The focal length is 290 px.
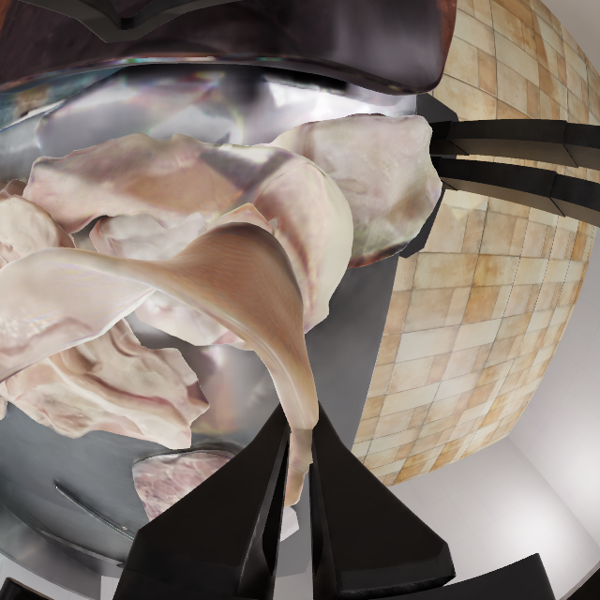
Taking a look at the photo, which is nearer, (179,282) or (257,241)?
(179,282)

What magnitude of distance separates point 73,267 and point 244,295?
0.185 feet

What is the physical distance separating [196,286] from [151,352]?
0.133 meters

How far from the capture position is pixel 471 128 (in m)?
0.448

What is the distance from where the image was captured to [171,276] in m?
0.068

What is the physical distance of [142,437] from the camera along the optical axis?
242 mm

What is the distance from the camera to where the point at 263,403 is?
27.4 centimetres

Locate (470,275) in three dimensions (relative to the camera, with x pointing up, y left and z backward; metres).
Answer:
(0.142, -0.973, -1.480)

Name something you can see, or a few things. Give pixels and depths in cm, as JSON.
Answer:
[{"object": "sharpening steel", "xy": [111, 524], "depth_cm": 31.4}, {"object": "pale pork skin", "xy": [316, 218], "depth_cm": 16.3}]

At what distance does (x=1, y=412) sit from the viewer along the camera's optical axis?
0.611 feet

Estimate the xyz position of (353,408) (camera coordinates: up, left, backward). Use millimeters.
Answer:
(-121, -60, -309)

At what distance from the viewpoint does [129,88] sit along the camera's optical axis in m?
0.136

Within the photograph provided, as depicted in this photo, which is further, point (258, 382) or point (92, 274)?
point (258, 382)

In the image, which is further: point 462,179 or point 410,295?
point 410,295

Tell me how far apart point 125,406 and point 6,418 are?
250mm

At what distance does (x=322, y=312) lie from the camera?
0.220 meters

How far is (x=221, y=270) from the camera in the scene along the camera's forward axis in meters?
0.078

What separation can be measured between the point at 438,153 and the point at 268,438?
79.1cm
